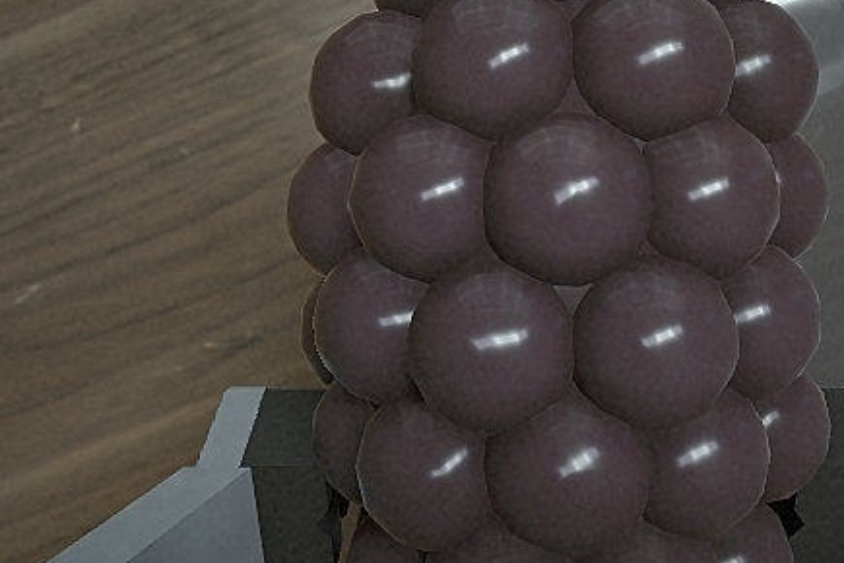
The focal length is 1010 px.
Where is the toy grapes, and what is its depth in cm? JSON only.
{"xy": [536, 148], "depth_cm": 9.3}
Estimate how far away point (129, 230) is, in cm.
26.6
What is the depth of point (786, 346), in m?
0.10
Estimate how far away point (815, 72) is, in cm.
10.7
